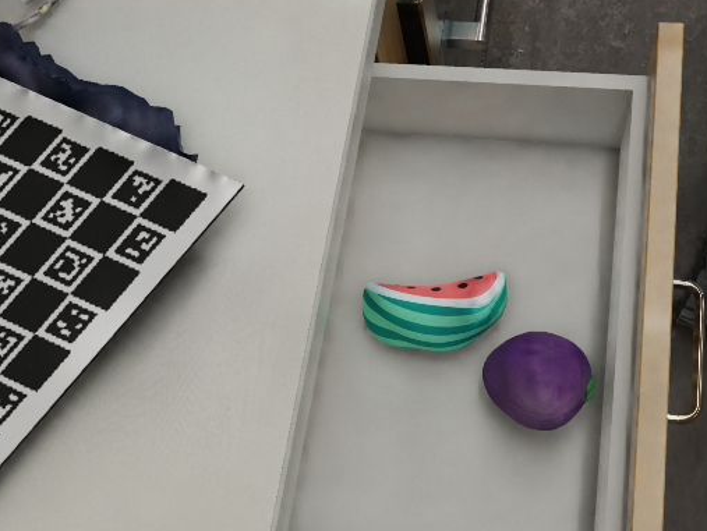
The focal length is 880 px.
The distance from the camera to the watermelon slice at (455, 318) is 26.7 in.
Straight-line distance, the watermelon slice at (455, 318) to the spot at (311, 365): 5.8 in.
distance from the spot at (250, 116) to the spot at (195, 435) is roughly 9.1 in
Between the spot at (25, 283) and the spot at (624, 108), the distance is 18.2 in.
